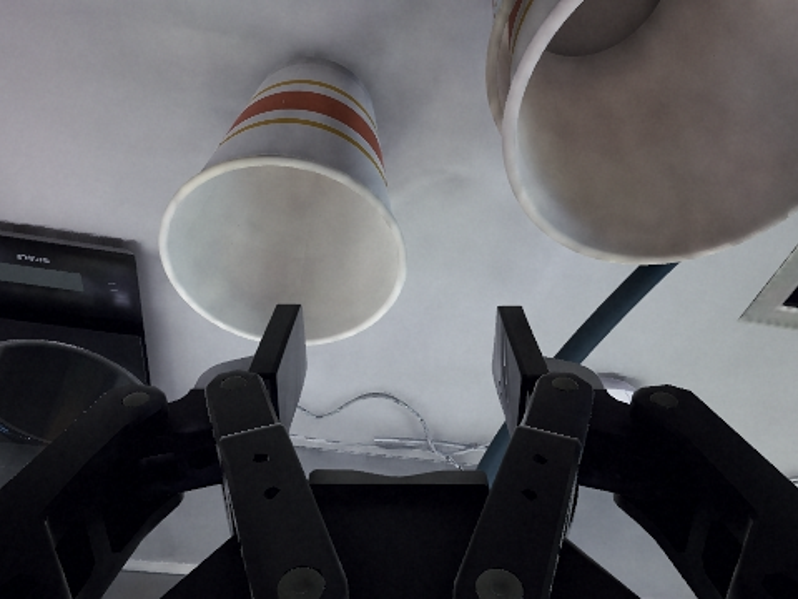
end effector to the black scale at (x=103, y=321) axial ... 185 mm
the dark teal cable at (x=650, y=275) L-R distance from jaws ... Right by 83 mm
TCP advance needed to reach the dark teal cable at (x=650, y=275) ... 31 mm
fingertip-to-paper cup at (x=280, y=202) distance ... 148 mm
offset from gripper axis to the point at (x=258, y=335) ... Left by 57 mm, down by 37 mm
the point at (x=743, y=165) distance (gripper tips) ... 110 mm
jaw tips to the point at (x=258, y=335) forward along the gripper's pointing direction ... 64 mm
hand-cam up/down offset from the tool axis to the dark teal cable at (x=650, y=275) ... Up by 3 mm
